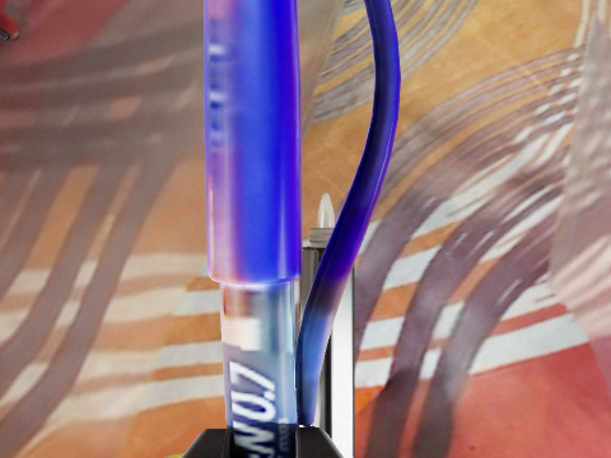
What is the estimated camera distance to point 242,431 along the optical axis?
10.7 cm

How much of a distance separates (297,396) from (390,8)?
4.3cm

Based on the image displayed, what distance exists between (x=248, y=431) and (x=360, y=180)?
3.0 centimetres

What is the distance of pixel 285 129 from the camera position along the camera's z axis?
0.336 feet

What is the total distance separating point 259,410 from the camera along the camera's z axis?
0.350 feet

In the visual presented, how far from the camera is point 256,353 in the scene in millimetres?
106

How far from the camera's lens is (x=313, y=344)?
0.107 meters

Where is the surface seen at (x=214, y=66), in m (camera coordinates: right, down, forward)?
(-0.009, -0.017, 0.102)

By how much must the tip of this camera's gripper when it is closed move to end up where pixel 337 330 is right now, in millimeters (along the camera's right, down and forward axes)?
(10, -11, 53)

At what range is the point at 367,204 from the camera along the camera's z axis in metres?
0.104

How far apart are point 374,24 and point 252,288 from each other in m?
0.031

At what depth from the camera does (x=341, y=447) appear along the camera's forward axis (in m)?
0.168

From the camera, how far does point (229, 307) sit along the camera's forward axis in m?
0.106

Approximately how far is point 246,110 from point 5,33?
0.238m

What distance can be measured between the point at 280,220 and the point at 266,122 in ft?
0.034

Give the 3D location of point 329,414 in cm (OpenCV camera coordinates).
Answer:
(0.4, 3.2, 16.7)

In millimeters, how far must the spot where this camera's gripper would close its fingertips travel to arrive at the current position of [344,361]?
56

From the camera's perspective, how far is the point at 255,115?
0.101 m

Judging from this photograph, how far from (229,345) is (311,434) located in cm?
1.3

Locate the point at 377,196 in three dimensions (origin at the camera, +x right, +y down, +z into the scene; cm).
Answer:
(0.8, -0.3, 10.4)
